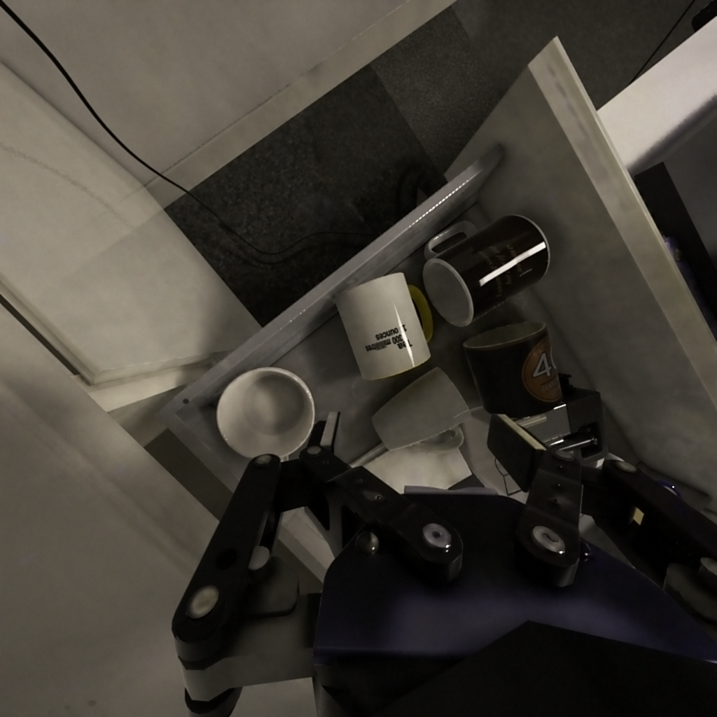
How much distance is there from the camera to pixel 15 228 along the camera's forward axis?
7.70 inches

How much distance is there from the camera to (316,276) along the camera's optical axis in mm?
996

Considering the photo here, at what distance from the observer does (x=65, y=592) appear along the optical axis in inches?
4.89

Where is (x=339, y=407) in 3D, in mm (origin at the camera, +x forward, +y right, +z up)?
(341, -25, -63)

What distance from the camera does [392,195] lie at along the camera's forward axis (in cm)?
101.6

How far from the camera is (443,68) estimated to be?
1.008 m

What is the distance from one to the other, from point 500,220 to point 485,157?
0.064 metres

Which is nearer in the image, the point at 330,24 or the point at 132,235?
the point at 132,235

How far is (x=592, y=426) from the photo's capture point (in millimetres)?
322

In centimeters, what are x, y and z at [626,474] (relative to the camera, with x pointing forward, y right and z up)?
(9.4, 9.6, -4.1)

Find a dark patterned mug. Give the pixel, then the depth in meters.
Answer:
(516, 378), 0.283 meters

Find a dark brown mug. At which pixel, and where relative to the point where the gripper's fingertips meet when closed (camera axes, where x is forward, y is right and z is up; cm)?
[468,267], offset (9.9, 7.8, 12.8)

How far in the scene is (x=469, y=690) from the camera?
30 millimetres

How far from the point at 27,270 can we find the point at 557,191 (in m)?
0.442

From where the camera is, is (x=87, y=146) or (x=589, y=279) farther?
(x=87, y=146)

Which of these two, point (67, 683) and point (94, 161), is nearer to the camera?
point (67, 683)

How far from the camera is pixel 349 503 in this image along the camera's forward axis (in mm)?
78

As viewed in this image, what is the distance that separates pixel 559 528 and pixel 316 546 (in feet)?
1.000

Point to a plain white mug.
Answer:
(418,409)

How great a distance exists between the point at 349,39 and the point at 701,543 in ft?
4.325

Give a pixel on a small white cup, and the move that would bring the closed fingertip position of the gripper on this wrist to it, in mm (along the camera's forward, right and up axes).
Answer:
(260,396), offset (156, -151, -10)
